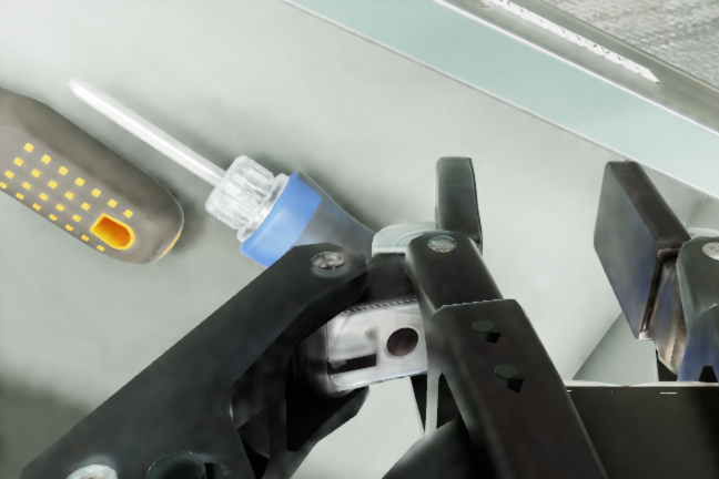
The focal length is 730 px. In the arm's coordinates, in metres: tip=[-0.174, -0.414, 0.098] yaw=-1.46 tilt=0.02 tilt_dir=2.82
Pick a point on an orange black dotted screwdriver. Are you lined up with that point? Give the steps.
Orange black dotted screwdriver: at (34, 175)
Where the gripper would land: (491, 64)
Offset right in the picture ≈ -0.155 m
Offset up in the picture ≈ -0.034 m
Picture right, in the arm's axes = (cos(yaw), sin(yaw)) = (cos(-1.46), sin(-1.46)) = (0.111, -0.994)
Picture up, in the arm's axes = (-sin(yaw), cos(yaw)) = (0.994, 0.111)
Move = offset right × picture right + offset up × picture up = -0.155 × (0.111, -0.994) + (-0.034) × (0.994, 0.111) = (-0.051, 0.150) m
New position = tip + move = (-0.174, -0.414) + (-0.051, 0.150) = (-0.225, -0.264) m
Length of the move = √((-0.051)² + 0.150²) = 0.158 m
Lined up (within 0.02 m)? 0.158 ≥ 0.02, so no
